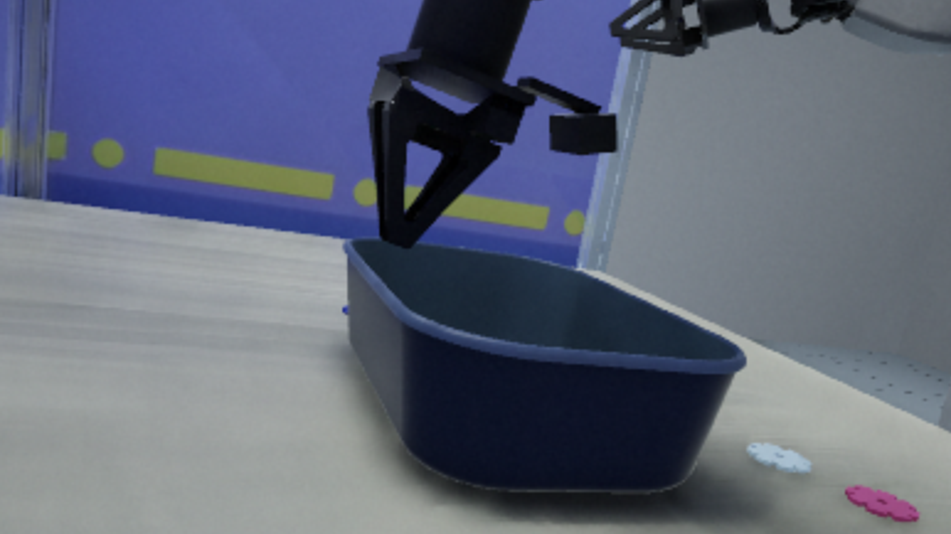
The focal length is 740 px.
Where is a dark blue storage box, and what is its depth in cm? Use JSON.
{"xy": [471, 380], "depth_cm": 28.9}
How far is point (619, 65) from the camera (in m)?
1.044
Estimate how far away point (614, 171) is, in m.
1.055
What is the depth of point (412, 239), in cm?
42.9
